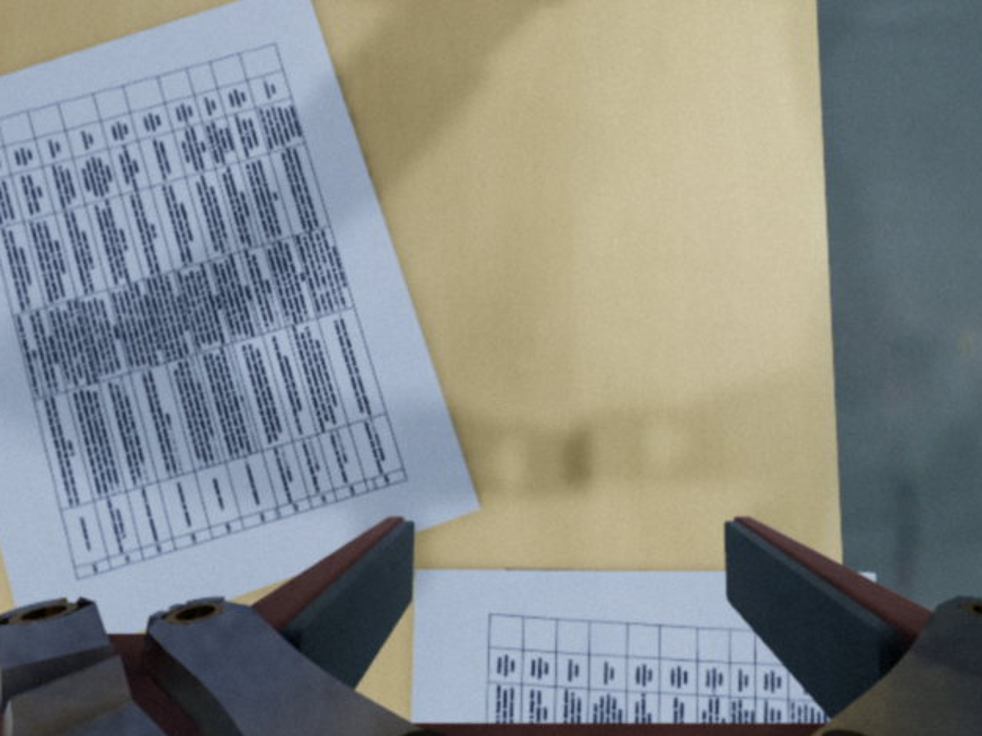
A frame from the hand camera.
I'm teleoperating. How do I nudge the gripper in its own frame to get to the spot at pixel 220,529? left 15.8 cm, down 2.2 cm, forward 9.6 cm
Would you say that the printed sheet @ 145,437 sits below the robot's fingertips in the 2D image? no
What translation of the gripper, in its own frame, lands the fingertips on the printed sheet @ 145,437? left 19.6 cm, up 2.1 cm, forward 9.4 cm
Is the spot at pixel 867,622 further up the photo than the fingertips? no
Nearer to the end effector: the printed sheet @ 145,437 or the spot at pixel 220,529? spot at pixel 220,529
